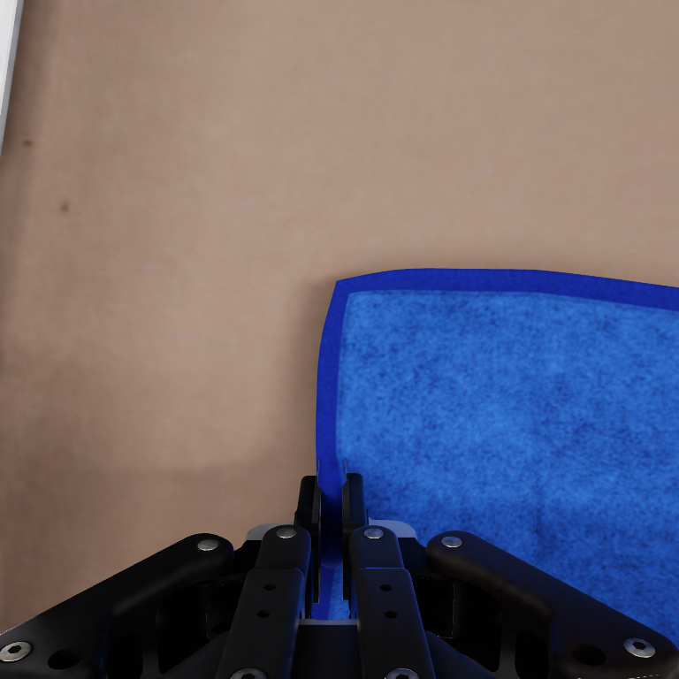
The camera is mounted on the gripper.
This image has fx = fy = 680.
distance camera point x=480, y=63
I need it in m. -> 0.209 m.
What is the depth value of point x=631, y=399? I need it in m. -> 0.204 m.
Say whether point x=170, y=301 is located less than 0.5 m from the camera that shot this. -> Yes.
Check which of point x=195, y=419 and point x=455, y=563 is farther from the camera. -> Point x=195, y=419.
